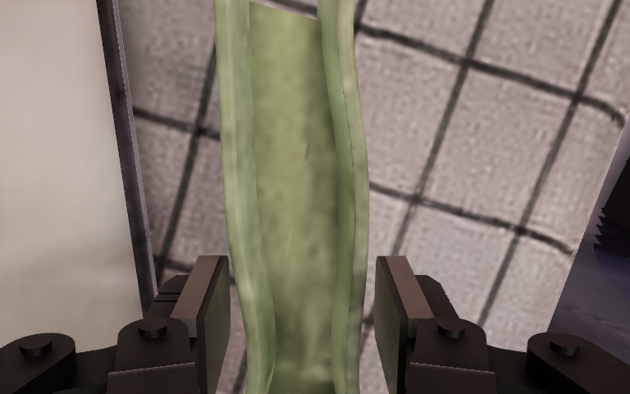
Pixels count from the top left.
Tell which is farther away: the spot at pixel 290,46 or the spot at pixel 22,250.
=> The spot at pixel 22,250
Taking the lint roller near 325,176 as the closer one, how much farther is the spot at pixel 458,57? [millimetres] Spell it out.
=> Forty-six millimetres
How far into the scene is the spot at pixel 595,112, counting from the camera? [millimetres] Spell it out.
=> Two hundred seven millimetres
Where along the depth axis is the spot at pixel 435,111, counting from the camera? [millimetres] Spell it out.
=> Two hundred six millimetres
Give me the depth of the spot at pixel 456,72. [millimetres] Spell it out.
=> Two hundred two millimetres
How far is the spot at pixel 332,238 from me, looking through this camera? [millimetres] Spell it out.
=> One hundred sixty millimetres
